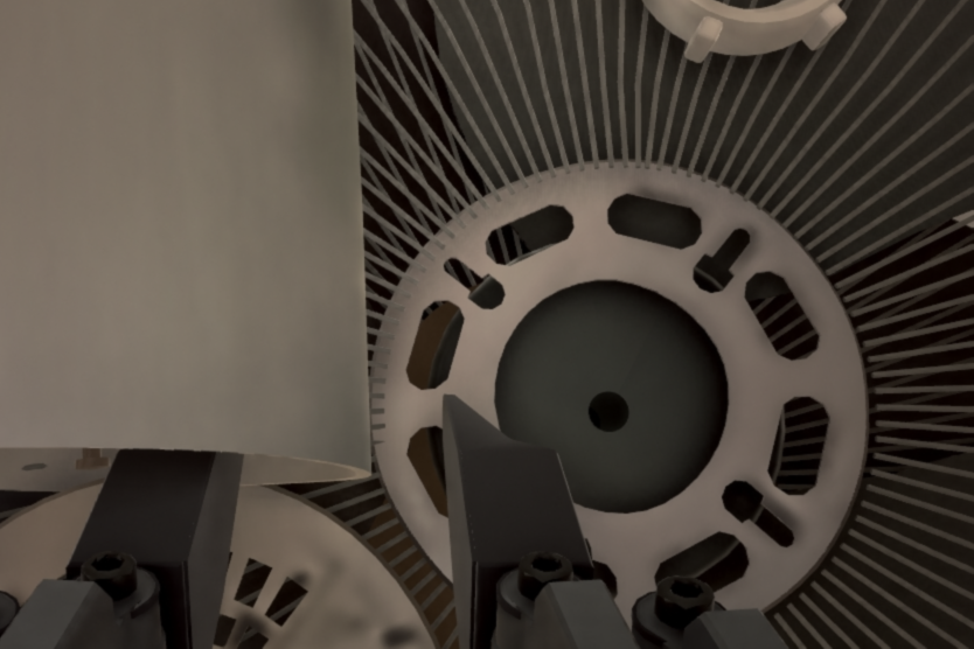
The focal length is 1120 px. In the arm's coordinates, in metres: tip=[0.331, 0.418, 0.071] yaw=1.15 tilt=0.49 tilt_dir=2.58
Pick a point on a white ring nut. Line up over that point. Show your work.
White ring nut: at (762, 29)
Going straight down, the gripper lands at: (343, 421)
Offset right in the image ~ 0.079 m
Offset up in the image ~ 0.075 m
Image right, in the arm's axes = (cos(yaw), sin(yaw)) = (cos(1.15), sin(1.15)) = (0.408, 0.913)
Image up, in the arm's axes = (-sin(yaw), cos(yaw)) = (-0.913, 0.408)
Move = offset right * image right + offset up * image up = 0.079 * (0.408, 0.913) + 0.075 * (-0.913, 0.408) = (-0.036, 0.103) m
New position = tip + move = (0.331, 0.418) + (-0.036, 0.103) = (0.295, 0.521) m
Length of the move = sqrt((-0.036)**2 + 0.103**2) = 0.109 m
Lined up before the move (within 0.02 m)? 0.109 >= 0.02, so no
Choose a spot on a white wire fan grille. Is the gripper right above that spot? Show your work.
White wire fan grille: at (633, 567)
Going straight down, the gripper lands at: (343, 421)
Offset right in the image ~ 0.055 m
Offset up in the image ~ -0.026 m
Image right, in the arm's axes = (cos(yaw), sin(yaw)) = (cos(1.15), sin(1.15)) = (0.408, 0.913)
Image up, in the arm's axes = (-sin(yaw), cos(yaw)) = (-0.913, 0.408)
Move = offset right * image right + offset up * image up = 0.055 * (0.408, 0.913) + (-0.026) * (-0.913, 0.408) = (0.046, 0.040) m
New position = tip + move = (0.331, 0.418) + (0.046, 0.040) = (0.377, 0.458) m
Length of the move = sqrt(0.046**2 + 0.040**2) = 0.061 m
Lined up (within 0.02 m)? 0.061 >= 0.02, so no
